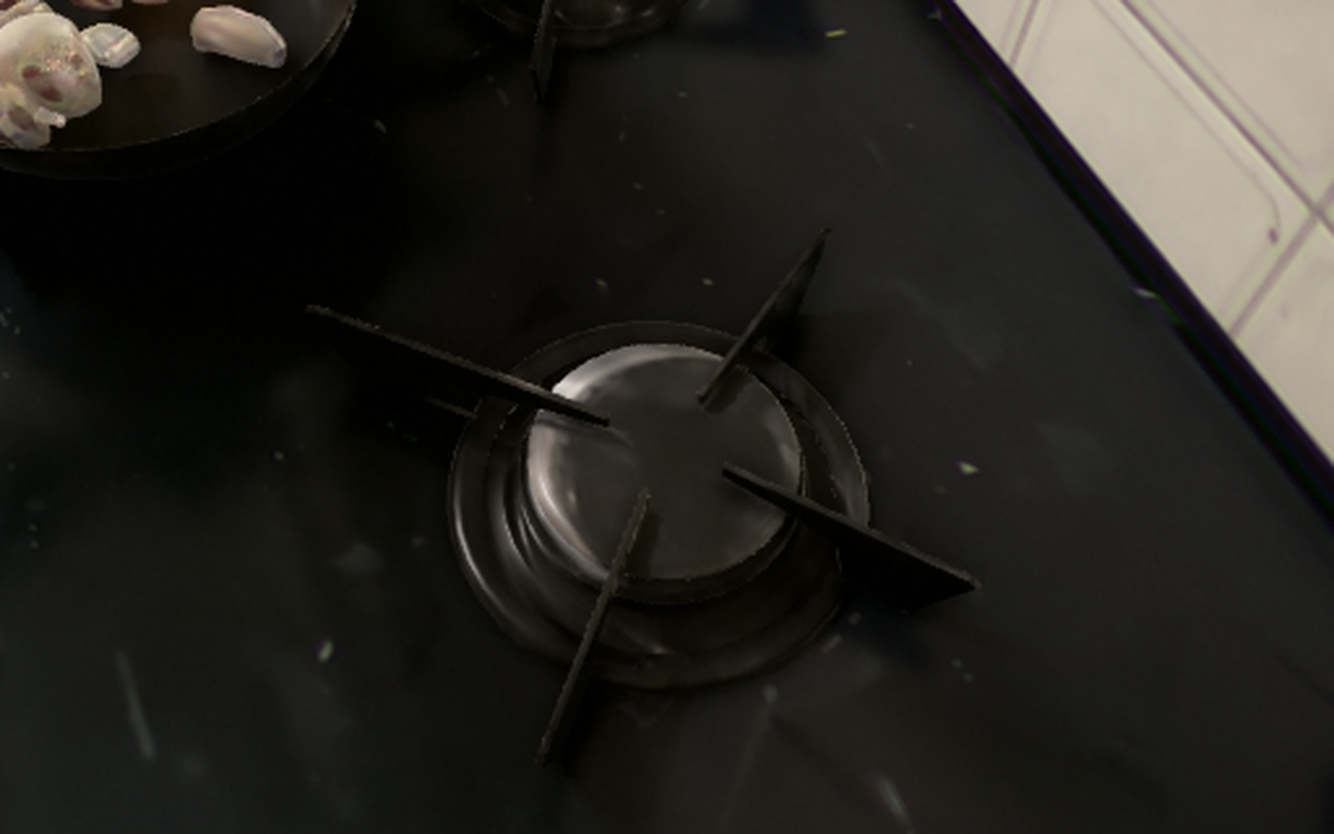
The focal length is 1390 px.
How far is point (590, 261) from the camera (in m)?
0.53
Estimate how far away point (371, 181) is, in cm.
54.3
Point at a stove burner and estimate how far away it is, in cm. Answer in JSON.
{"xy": [634, 587], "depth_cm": 43.4}
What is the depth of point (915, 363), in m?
0.51
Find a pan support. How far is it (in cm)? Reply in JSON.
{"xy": [394, 353], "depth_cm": 46.5}
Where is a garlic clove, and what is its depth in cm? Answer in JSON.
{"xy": [256, 32], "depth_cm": 50.5}
